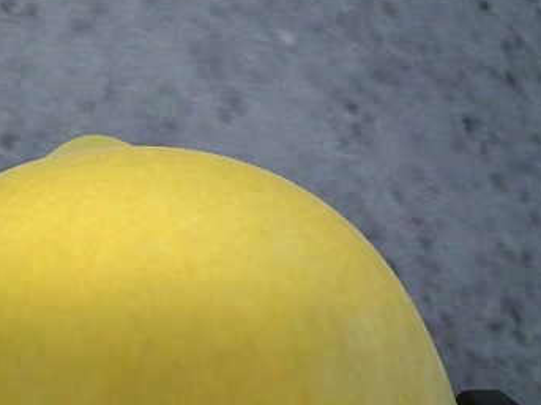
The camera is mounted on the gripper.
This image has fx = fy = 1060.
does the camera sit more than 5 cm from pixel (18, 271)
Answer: Yes
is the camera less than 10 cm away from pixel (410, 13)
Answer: No
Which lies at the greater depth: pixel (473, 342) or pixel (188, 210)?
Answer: Pixel (473, 342)
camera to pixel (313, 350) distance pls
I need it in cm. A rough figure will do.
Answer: ~10 cm
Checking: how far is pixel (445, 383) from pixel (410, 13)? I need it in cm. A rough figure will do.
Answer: ~11 cm
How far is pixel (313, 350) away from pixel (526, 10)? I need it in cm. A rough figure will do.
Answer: ~14 cm
